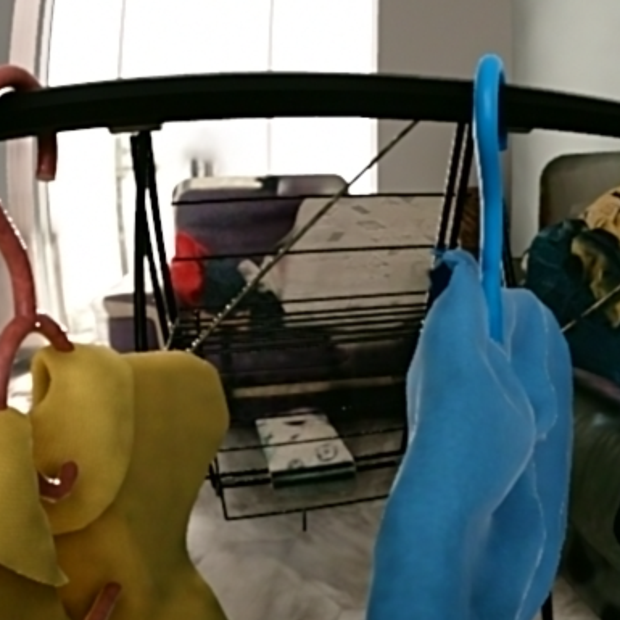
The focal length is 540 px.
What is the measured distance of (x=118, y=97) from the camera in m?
0.147

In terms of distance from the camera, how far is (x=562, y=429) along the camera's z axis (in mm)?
349

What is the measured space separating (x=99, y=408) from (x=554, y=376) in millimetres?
287

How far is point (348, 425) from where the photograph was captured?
1.841 meters

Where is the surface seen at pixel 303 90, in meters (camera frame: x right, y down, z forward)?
(-0.004, -0.066, 0.154)

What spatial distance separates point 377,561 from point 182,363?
0.764ft

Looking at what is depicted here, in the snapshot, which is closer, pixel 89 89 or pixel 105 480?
pixel 89 89

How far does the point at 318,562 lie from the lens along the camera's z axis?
1.127m

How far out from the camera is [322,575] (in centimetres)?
108.1

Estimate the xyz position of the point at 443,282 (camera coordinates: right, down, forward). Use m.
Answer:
(0.059, -0.012, 0.232)

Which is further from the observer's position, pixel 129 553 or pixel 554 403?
pixel 554 403

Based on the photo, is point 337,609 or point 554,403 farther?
point 337,609

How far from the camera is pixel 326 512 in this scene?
1326 mm

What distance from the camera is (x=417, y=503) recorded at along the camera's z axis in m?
0.096

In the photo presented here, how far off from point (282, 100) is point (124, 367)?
0.422ft

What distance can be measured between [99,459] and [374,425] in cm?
169.9

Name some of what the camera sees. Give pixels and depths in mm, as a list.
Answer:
- blue cloth [454,561]: 88 mm
- black drying rack [181,102]: 151 mm
- blue hanger hook [488,169]: 162 mm

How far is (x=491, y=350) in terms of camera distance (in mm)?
156
